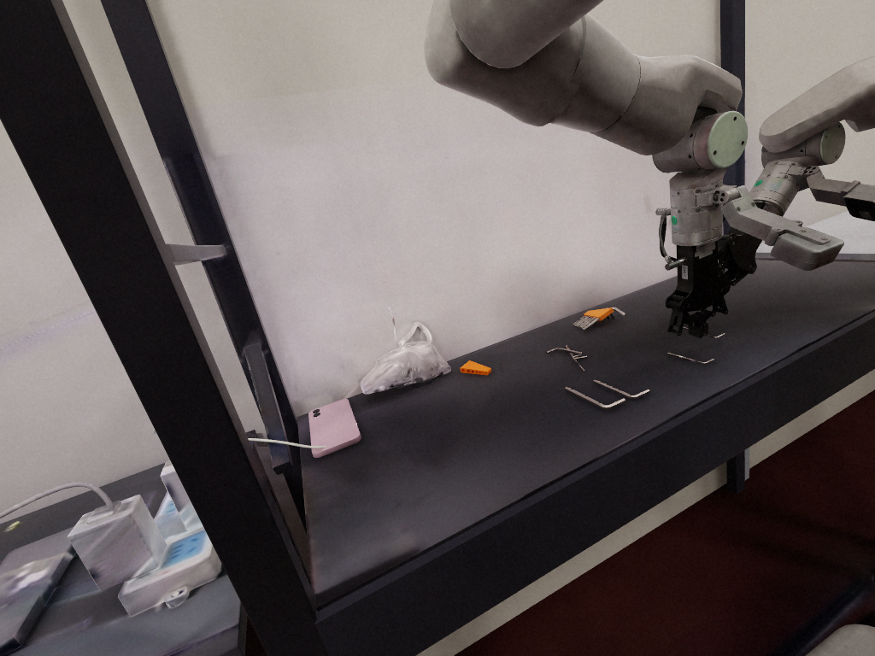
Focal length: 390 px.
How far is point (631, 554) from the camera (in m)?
1.092
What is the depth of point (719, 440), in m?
0.475
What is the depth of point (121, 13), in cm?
48.1
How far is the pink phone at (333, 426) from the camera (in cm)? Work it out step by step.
True span ≈ 6.9 cm
Opposite edges: (310, 435), (355, 419)
Apparent span = √((355 - 310)² + (435 - 419)²) = 48 px
Depth = focal length · true span / apparent span = 390 · 6.9 / 48 = 56.1 cm
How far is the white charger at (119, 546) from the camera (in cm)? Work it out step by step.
True span ≈ 7.1 cm
Opposite edges: (99, 507), (135, 576)
Apparent span = √((135 - 99)² + (576 - 507)²) = 78 px
Depth = focal length · true span / apparent span = 390 · 7.1 / 78 = 35.5 cm
